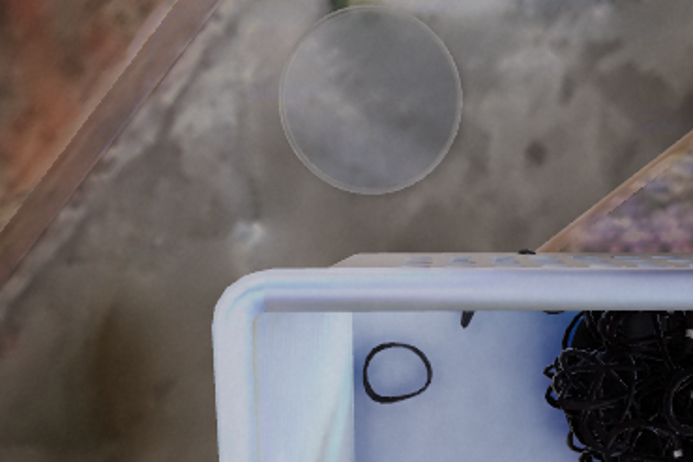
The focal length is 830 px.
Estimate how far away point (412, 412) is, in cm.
23.8
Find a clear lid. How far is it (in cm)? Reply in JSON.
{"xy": [386, 129], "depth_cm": 37.3}
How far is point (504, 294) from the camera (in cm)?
12.1
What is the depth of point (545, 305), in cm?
12.2
